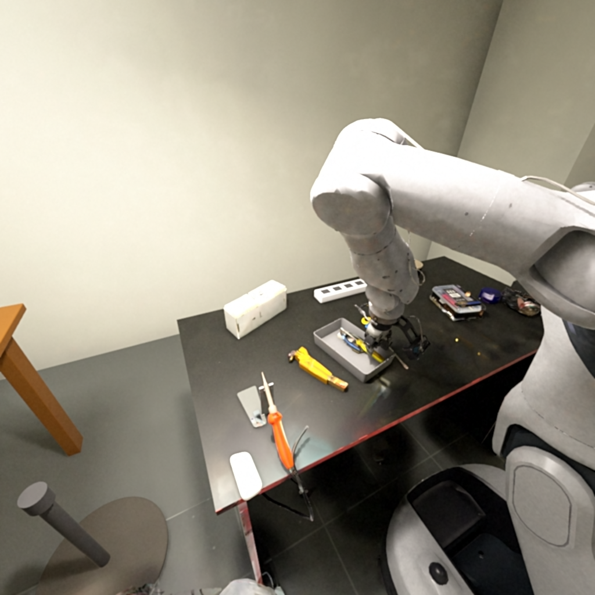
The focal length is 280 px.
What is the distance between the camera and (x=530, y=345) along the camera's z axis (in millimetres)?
878

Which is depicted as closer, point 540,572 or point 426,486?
point 540,572

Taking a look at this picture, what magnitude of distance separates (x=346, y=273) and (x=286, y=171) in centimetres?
108.5

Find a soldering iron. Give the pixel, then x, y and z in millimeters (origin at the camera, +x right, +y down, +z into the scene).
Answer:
(287, 456), at (-20, 311, 543)

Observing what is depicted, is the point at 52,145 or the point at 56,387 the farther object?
the point at 56,387

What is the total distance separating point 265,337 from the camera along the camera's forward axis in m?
0.89

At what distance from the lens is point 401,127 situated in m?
2.07

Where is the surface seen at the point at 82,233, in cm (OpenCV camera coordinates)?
(-118.2, -34.9, 152.9)

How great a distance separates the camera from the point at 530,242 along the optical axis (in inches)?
11.09

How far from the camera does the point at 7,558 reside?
1.03m

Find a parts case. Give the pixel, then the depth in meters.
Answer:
(451,295), 1.024 meters

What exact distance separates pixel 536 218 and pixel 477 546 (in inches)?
44.44

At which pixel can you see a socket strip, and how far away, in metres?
(337, 293), 1.066 metres

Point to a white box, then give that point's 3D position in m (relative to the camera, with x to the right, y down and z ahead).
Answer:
(239,311), at (-0.179, 0.044, 0.852)

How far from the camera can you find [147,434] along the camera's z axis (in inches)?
56.59

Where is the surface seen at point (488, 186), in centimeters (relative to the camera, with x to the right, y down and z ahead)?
(19.4, -11.2, 28.1)

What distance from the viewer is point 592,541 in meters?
0.49

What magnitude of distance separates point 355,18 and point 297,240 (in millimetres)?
1328

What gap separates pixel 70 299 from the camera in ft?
5.46

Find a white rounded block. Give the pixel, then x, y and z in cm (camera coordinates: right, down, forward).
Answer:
[243, 463], at (-10.7, 32.9, 55.2)

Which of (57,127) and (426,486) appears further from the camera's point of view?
(57,127)

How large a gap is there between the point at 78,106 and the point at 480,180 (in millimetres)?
1733
